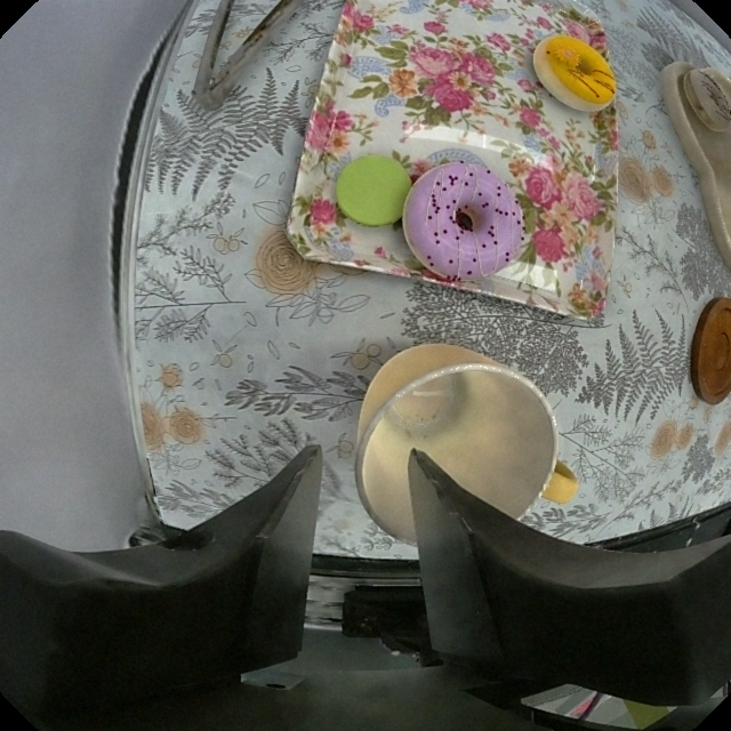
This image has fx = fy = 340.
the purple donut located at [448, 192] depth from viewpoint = 15.9 cm.
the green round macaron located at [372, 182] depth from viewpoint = 17.8 cm.
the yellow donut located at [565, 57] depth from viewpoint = 12.9 cm.
